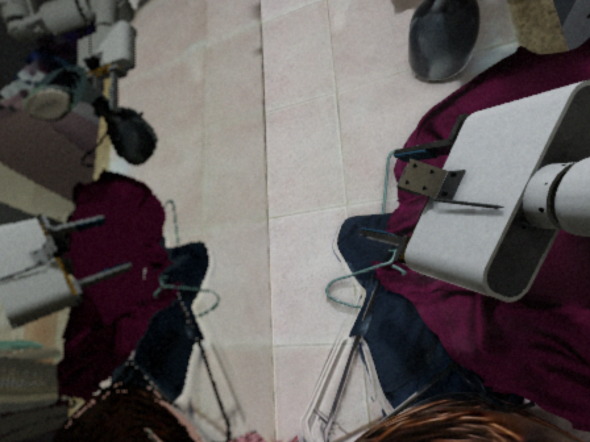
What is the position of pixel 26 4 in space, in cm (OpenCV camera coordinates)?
(-19.0, -14.9, 22.2)

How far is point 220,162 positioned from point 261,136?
271mm

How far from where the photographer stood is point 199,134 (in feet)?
1.516

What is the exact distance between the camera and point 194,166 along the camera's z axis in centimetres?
43.1

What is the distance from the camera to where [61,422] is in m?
0.178

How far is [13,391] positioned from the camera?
6.08 inches

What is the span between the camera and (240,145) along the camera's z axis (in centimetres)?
62.3

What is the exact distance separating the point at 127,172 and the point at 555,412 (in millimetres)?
583

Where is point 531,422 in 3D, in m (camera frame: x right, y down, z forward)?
(0.285, 0.264, 0.476)

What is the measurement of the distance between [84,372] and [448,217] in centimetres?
32.2

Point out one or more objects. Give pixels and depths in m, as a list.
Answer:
- navy blue garment [402,354]: 0.546 m

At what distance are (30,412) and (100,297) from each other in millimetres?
90

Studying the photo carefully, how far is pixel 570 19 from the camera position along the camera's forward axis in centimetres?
128.5

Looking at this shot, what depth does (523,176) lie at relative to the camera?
29.3cm

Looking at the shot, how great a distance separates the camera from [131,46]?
0.339m
